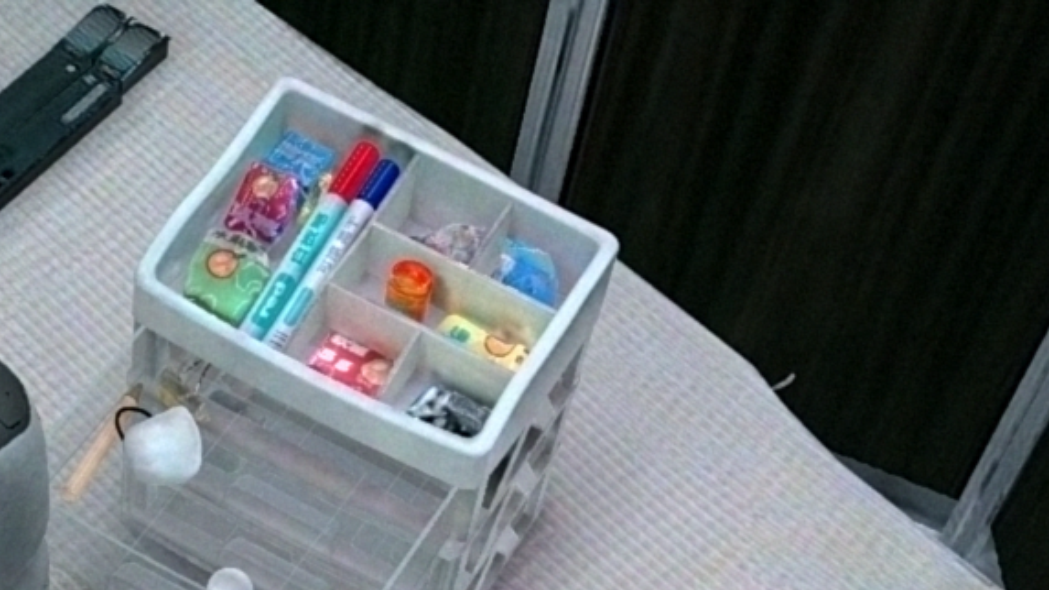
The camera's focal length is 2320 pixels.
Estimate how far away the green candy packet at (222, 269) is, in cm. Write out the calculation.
True size ~ 4.3 cm
Endpoints: (194, 252), (259, 292)
Size in the image = sqrt((259 - 194)**2 + (292 - 252)**2) = 76 px
Distance from the camera = focal length * true size / size in the image = 2320 * 4.3 / 76 = 131.3 cm
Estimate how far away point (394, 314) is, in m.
1.221
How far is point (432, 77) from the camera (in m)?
2.229
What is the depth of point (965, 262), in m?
2.049
